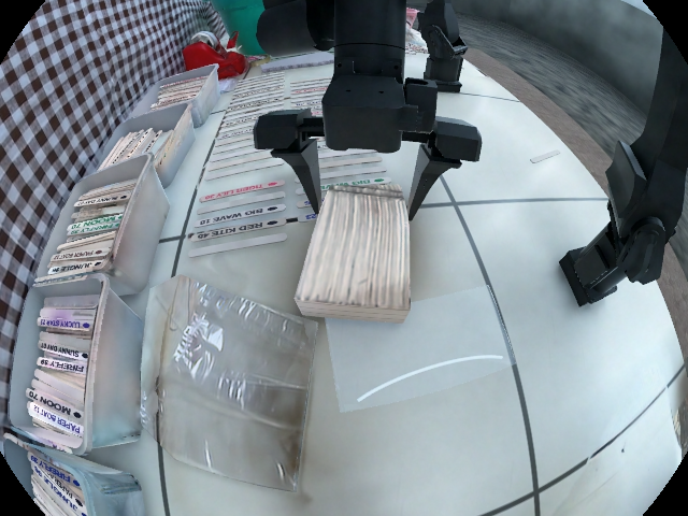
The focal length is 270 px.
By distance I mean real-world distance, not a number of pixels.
What's the as-the-crow-flies distance from the spot at (253, 373) to the spot at (317, 299)? -> 84 mm
Quick one: depth of the spot at (162, 58)? -> 410 mm
What is the Euclidean distance between the spot at (634, 215) and the spot at (335, 255)? -> 250 mm
Find the distance between the spot at (317, 299) and the camera. -> 195 mm
How far away from the viewer does the spot at (253, 373) sit? -> 199 mm
So how far away from us is the spot at (634, 215) in this picture? -> 120 mm
Estimate the camera's range to the spot at (335, 255). -> 215 mm
Camera-to-spot at (167, 175) range? -> 313 mm
